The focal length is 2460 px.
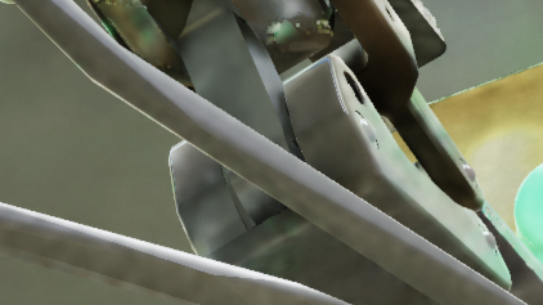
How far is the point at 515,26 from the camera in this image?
719mm

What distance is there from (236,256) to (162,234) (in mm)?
374

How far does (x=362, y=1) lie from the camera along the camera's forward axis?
14.09 inches

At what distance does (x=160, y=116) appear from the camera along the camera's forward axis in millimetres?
255

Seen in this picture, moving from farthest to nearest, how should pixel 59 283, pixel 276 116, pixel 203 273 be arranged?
pixel 59 283 → pixel 276 116 → pixel 203 273

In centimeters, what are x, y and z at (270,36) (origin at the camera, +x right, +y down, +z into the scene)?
(0.0, -1.6, 33.5)

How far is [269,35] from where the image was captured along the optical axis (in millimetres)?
335

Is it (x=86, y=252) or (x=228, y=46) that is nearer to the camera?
(x=86, y=252)

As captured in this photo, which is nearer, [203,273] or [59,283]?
[203,273]

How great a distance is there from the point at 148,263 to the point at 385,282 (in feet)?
0.411

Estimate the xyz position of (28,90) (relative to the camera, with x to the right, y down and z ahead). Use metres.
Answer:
(-0.072, -0.018, 0.737)

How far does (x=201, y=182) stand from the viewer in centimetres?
32.5

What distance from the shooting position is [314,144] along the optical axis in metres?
0.319

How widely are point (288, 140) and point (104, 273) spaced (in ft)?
0.336

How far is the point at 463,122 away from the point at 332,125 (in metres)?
0.257

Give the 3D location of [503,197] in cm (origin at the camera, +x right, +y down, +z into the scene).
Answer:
(5.7, 1.1, 60.0)

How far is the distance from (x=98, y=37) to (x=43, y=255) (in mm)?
43

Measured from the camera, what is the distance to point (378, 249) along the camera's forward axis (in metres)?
0.241

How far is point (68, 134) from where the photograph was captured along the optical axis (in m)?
0.724

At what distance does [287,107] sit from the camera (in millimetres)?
334

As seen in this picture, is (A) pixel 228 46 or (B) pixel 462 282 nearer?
(B) pixel 462 282

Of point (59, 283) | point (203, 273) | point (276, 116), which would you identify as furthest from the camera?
point (59, 283)
